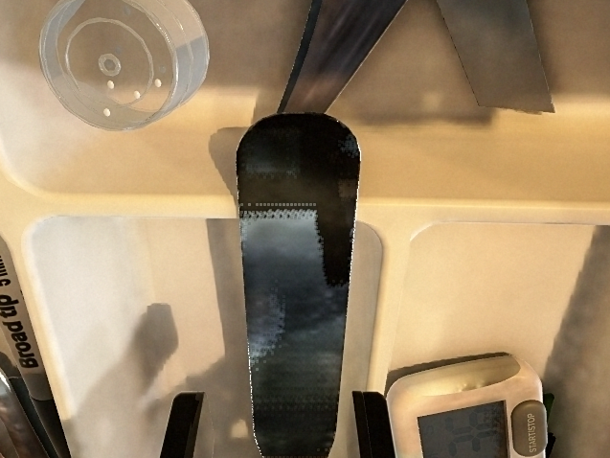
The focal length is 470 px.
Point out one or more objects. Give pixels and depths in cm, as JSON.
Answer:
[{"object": "clear cup", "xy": [146, 42], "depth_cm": 10.6}, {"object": "grey slab", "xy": [495, 38], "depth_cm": 12.8}]

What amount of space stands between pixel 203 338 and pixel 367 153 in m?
0.10

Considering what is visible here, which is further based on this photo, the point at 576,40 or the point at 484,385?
the point at 484,385

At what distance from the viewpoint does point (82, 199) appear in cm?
10.6

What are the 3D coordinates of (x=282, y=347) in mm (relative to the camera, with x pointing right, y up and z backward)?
(-7, -33, -134)

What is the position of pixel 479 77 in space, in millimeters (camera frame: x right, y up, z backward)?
(50, 44, -135)

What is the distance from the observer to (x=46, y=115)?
0.11m

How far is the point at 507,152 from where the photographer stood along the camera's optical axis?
131mm

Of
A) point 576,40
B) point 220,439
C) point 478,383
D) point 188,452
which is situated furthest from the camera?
point 220,439

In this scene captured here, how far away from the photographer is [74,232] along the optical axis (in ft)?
0.43

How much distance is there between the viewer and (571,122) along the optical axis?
143mm

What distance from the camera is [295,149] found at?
0.10 metres

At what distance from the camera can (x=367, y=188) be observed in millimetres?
113

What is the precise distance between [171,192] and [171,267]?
66mm

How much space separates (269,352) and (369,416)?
0.144ft

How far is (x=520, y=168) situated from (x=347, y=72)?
54mm

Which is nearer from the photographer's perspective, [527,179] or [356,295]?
[527,179]

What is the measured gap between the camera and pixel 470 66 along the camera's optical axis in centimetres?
13.4
